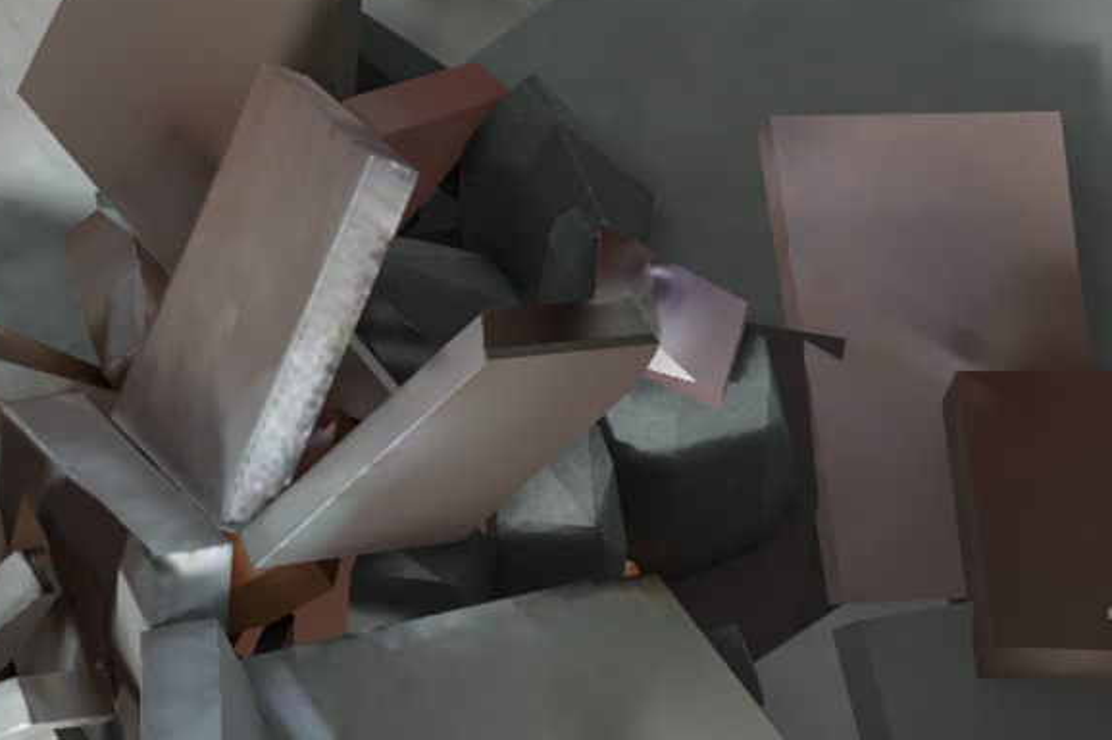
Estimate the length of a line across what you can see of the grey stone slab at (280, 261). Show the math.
Physical span ~ 12.9 cm
Edge pixels: (182, 489), (347, 109)
Span in the image = sqrt((347 - 182)**2 + (489 - 109)**2) = 414 px
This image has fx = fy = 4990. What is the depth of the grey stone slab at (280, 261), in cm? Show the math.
Distance = focal length * physical span / span in the image = 4990 * 12.9 / 414 = 155.5 cm
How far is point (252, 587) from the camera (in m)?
1.594
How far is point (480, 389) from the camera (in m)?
1.492
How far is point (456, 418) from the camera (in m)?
1.498
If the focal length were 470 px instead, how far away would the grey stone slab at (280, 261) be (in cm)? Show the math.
Distance = focal length * physical span / span in the image = 470 * 12.9 / 414 = 14.6 cm
